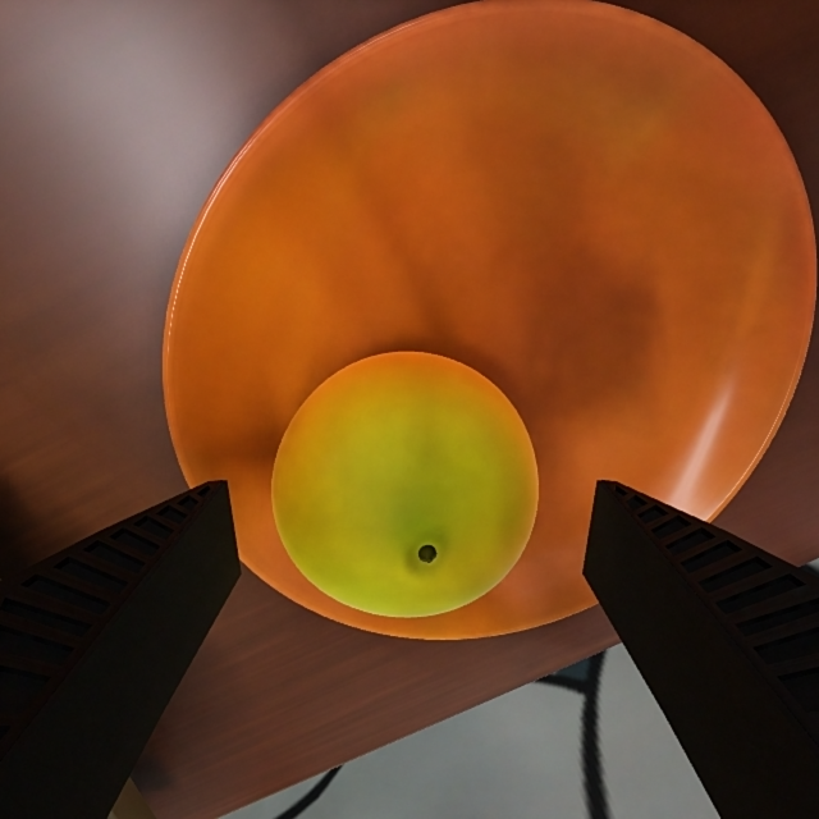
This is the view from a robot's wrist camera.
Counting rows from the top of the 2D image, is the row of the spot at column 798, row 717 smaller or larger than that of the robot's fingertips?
The row number is larger for the spot at column 798, row 717.

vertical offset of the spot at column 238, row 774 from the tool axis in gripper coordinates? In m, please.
Move 0.200 metres down.

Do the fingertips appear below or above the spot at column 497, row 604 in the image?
In the image, the fingertips are above the spot at column 497, row 604.

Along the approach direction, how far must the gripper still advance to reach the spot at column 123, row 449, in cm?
About 2.7 centimetres along the axis.

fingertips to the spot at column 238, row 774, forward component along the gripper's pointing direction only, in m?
0.052 metres.

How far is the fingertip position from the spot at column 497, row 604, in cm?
Estimated at 9.1 centimetres.

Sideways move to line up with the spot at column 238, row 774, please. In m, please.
Looks like 0.092 metres left.

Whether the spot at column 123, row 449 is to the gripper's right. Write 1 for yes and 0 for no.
0

